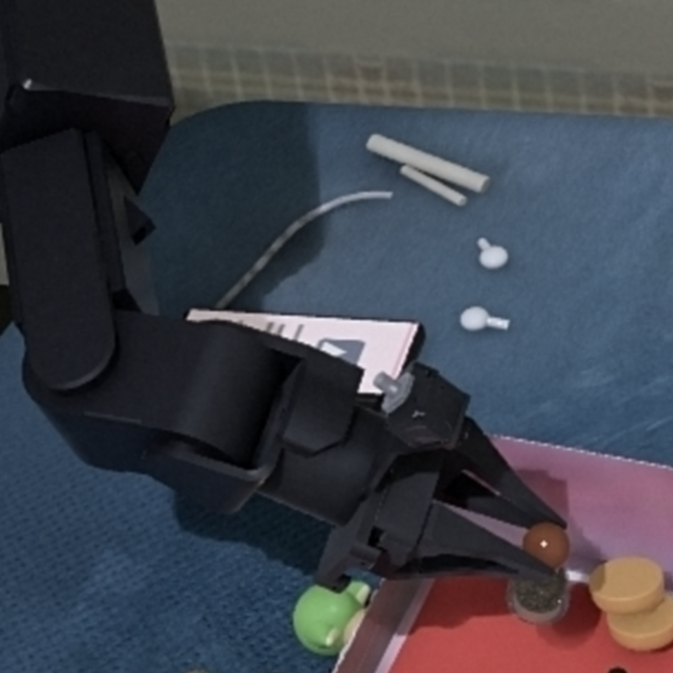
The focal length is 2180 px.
What depth would a depth sensor at the camera report for the speckled glass container seen at column 535, row 603 (centimeters)?
105.6 cm
need distance the off-white rods seen at column 411, row 162 to the speckled glass container seen at column 535, row 603
(in centimeters)
49.4 cm
Camera distance of the off-white rods seen at column 411, row 162 (centimeters)?
148.0 cm
Tell me how far into the scene the spot at column 389, row 594 sits, measured from the camera. (in centimeters)
114.2 cm
